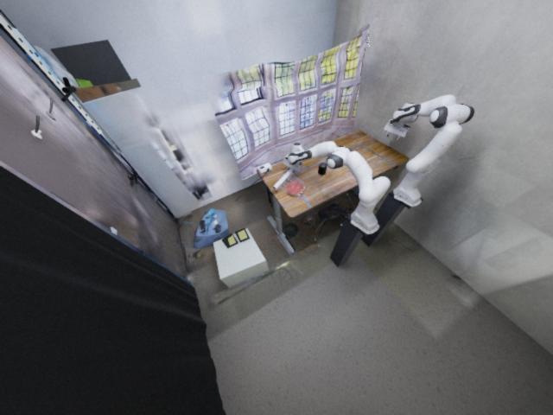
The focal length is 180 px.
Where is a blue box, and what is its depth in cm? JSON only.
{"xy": [206, 241], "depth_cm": 221.8}
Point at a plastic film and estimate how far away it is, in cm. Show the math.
Location: (300, 188)
Edge pixels: (281, 177), (303, 198)
Apparent span = sqrt((303 - 281)^2 + (198 - 177)^2) = 30 px
True span: about 28.5 cm
Distance from the camera = focal length * true span / apparent span = 180 * 28.5 / 30 = 171.0 cm
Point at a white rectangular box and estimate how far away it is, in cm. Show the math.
Location: (236, 247)
Edge pixels: (228, 235), (247, 279)
Apparent span = sqrt((247 - 228)^2 + (279 - 235)^2) = 48 px
True span: about 54.7 cm
Distance from the camera = focal length * true span / apparent span = 180 * 54.7 / 48 = 205.1 cm
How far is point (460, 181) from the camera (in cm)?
157.2
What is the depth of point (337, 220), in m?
2.482
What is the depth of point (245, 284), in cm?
203.4
